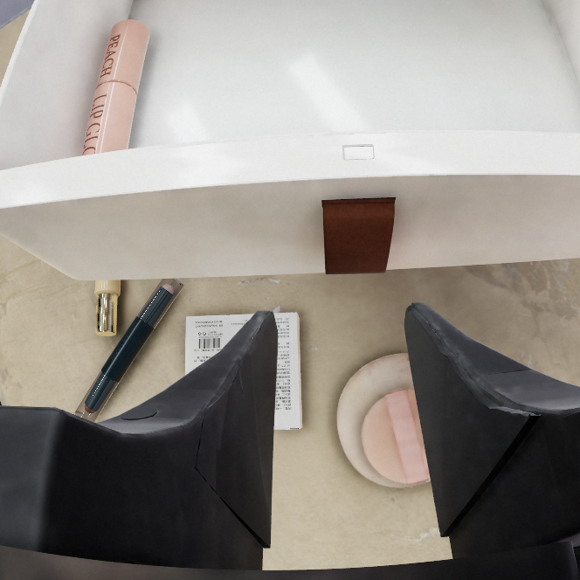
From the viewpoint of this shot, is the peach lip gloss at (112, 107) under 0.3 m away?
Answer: yep
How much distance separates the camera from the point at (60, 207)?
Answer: I'd say 13.3 cm.
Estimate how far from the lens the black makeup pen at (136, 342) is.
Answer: 34.1 cm, roughly.
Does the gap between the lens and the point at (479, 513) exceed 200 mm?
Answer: nope
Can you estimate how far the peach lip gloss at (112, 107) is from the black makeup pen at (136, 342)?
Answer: Estimated: 18.6 cm.
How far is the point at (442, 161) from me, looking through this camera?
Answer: The depth is 12.0 cm.
